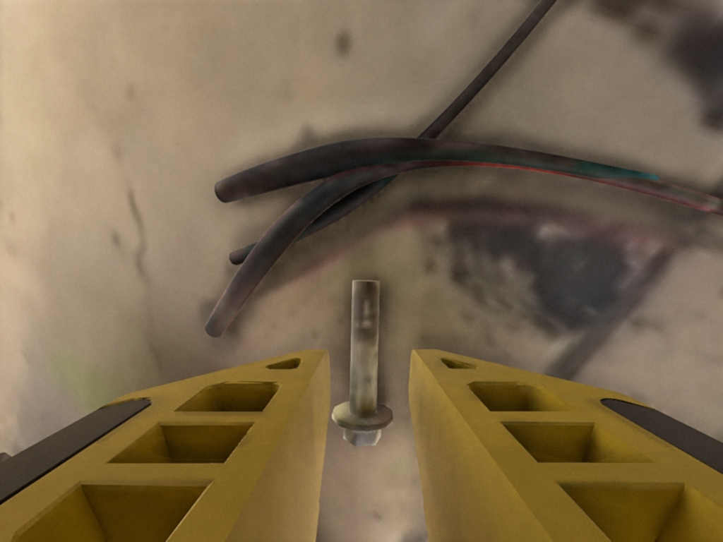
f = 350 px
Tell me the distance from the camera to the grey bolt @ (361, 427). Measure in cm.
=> Its depth is about 7.7 cm.
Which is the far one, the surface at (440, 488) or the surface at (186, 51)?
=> The surface at (186, 51), by depth.
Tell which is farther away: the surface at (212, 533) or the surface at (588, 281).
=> Probably the surface at (588, 281).
